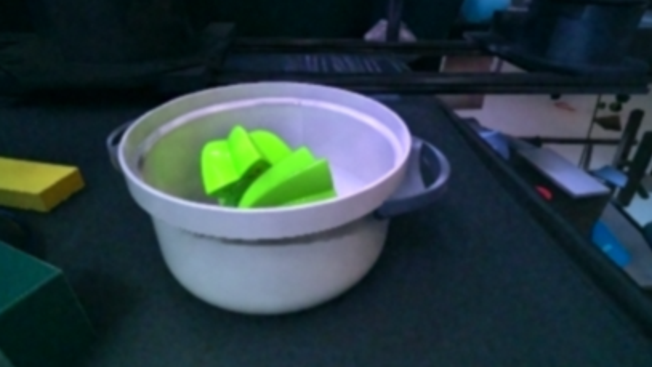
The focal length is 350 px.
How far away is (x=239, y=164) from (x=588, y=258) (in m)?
0.179

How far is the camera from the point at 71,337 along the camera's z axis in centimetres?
12.2

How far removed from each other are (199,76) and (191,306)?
0.719 ft

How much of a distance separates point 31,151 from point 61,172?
0.073m

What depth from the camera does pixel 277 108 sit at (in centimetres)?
19.9

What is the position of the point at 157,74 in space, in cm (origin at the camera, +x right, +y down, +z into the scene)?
(-14.3, -9.4, 29.6)

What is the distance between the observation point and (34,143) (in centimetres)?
25.6

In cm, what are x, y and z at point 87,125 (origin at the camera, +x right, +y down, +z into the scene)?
(-19.0, -4.7, 28.2)

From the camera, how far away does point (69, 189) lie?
0.660 feet

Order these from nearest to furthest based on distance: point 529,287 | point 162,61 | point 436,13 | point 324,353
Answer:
point 324,353 < point 529,287 < point 162,61 < point 436,13

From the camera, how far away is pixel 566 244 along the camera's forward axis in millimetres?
180

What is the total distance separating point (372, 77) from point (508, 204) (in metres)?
0.200

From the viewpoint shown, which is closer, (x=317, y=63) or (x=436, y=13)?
(x=317, y=63)

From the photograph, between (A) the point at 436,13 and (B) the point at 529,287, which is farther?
(A) the point at 436,13

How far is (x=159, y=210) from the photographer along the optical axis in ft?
0.360

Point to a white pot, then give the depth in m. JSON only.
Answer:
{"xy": [242, 266], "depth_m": 0.119}

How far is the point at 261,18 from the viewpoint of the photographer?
53.5 cm

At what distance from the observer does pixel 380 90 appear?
0.360 metres
